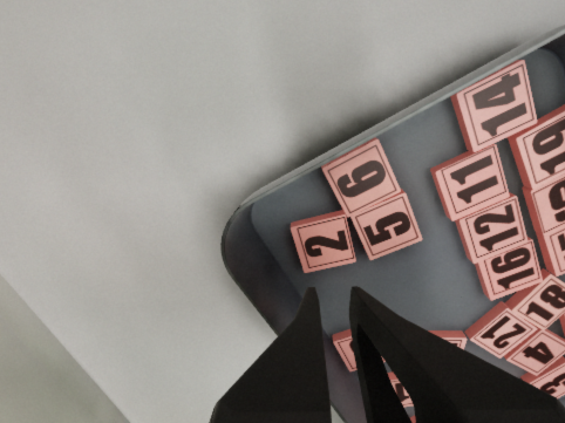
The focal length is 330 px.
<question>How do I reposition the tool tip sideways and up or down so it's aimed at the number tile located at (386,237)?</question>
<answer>Right: 35 mm, up: 1 mm.</answer>
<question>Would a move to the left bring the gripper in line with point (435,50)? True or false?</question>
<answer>False.</answer>
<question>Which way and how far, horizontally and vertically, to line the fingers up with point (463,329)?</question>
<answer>Right: 95 mm, down: 69 mm.</answer>
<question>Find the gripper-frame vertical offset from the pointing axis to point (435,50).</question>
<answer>Up: 90 mm.</answer>
